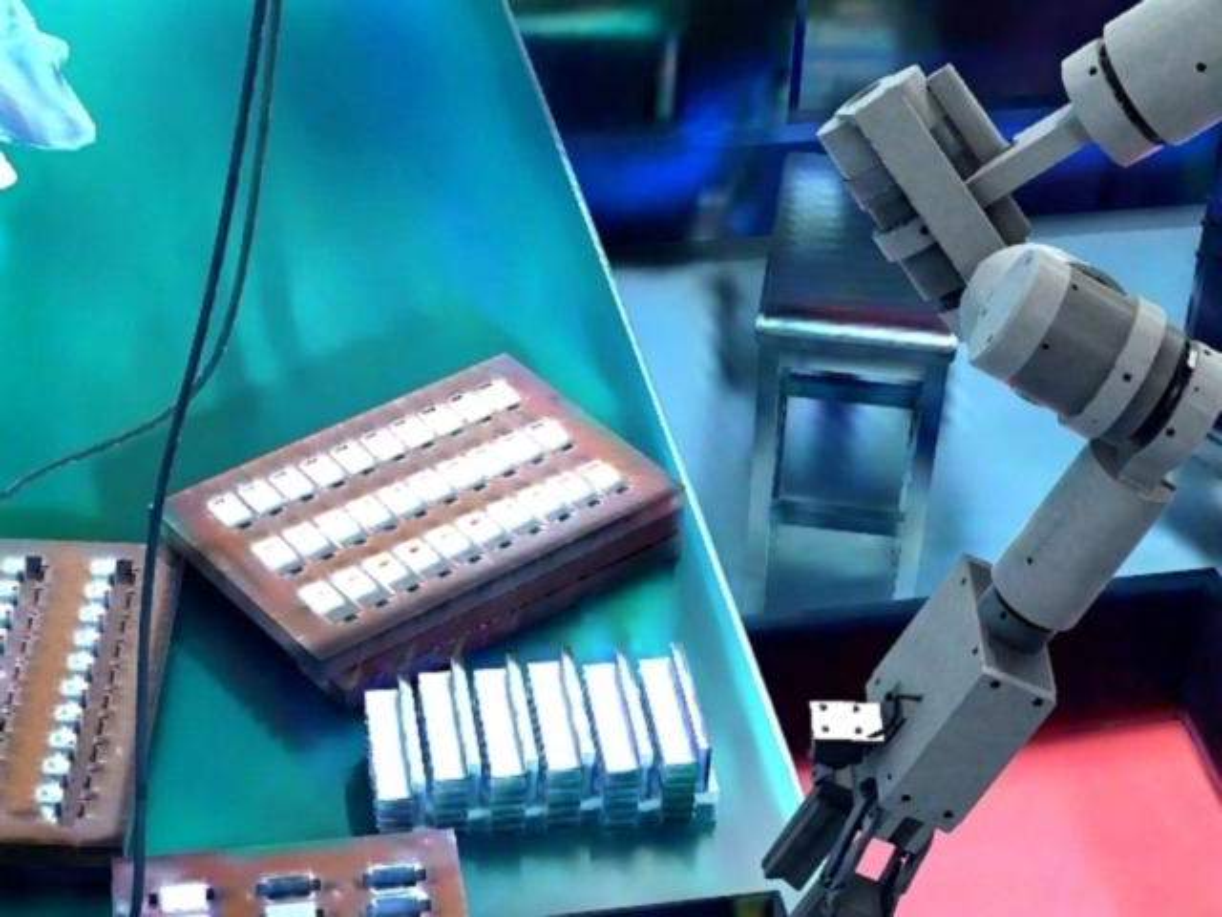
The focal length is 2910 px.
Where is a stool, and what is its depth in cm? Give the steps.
Pixel: (812, 321)
Opposite edges: (758, 382), (944, 390)
Size in pixels = sqrt((944 - 758)^2 + (390 - 382)^2) = 186 px
True size ≈ 17.3 cm
Depth = focal length * true size / size in pixels = 2910 * 17.3 / 186 = 270.7 cm
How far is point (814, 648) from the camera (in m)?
2.178
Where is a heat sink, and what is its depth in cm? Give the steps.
Pixel: (461, 805)
Opposite edges: (441, 672), (467, 838)
Size in pixels = sqrt((467 - 441)^2 + (838 - 672)^2) = 168 px
True size ≈ 10.4 cm
Depth = focal length * true size / size in pixels = 2910 * 10.4 / 168 = 180.1 cm
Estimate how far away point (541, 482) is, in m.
1.868
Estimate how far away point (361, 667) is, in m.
1.748
